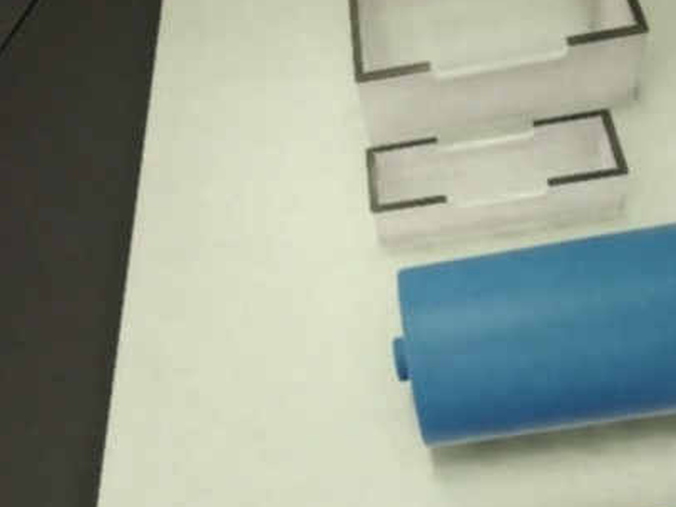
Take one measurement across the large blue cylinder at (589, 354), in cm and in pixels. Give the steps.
True span ≈ 3.1 cm
Edges: (571, 239), (601, 423)
Span in the image = sqrt((601 - 571)^2 + (423 - 239)^2) = 186 px
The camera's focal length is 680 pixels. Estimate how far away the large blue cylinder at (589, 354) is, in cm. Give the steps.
Depth = focal length * true span / span in the image = 680 * 3.1 / 186 = 11.3 cm
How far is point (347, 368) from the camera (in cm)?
14.4
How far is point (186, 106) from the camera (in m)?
0.191
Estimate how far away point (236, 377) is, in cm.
14.7
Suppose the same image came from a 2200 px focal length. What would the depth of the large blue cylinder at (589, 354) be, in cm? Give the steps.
Depth = focal length * true span / span in the image = 2200 * 3.1 / 186 = 36.7 cm
